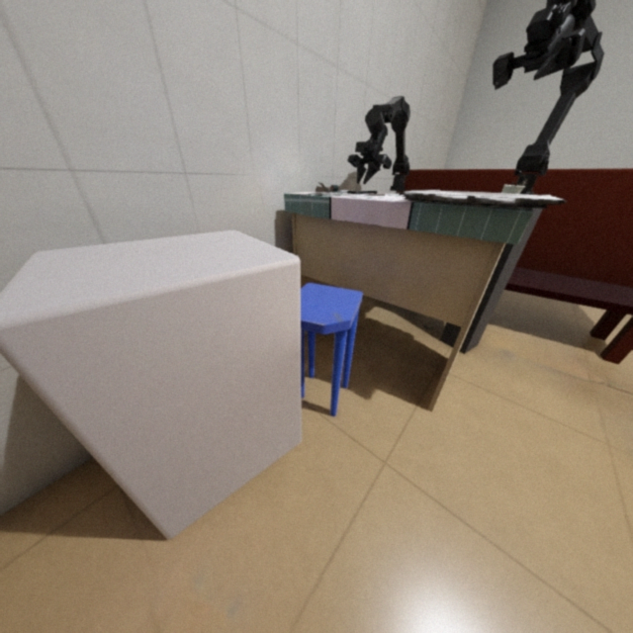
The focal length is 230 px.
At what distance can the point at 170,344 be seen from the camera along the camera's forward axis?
1.227 feet

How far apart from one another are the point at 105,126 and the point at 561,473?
159.3 centimetres

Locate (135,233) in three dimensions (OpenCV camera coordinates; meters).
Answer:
(-0.504, -0.231, 0.641)

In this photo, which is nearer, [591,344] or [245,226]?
[245,226]

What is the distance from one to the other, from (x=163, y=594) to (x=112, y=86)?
1142 mm

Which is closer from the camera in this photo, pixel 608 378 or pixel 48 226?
pixel 48 226

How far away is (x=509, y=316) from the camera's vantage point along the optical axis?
158.8 cm

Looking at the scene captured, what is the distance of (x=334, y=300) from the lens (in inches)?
29.19

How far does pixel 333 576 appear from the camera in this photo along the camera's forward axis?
1.757 feet

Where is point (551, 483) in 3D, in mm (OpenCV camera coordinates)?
(725, 514, 709)

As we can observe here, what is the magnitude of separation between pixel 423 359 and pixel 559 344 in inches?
33.39

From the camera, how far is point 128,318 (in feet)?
1.06

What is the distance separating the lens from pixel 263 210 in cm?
93.4

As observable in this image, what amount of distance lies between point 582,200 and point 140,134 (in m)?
2.01

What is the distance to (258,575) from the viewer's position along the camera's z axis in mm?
535

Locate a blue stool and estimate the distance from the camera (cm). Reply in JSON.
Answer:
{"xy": [328, 307], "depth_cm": 70.1}

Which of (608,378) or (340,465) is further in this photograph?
(608,378)

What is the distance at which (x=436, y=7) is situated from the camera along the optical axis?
1.39m
